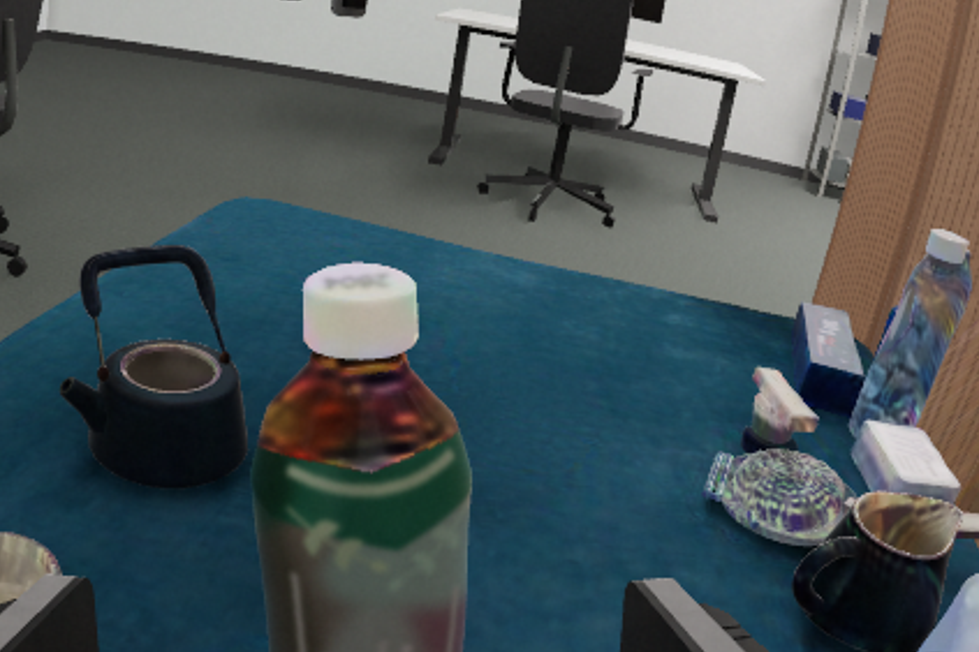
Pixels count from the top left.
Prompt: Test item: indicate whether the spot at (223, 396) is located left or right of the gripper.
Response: Left.

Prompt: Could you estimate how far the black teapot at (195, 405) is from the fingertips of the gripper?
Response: 14 in.

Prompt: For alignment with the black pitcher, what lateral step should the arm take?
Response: 11 in to the right.

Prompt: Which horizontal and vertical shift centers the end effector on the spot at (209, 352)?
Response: 4 in to the left / 0 in up.

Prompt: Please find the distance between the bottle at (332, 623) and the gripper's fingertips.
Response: 4 in.

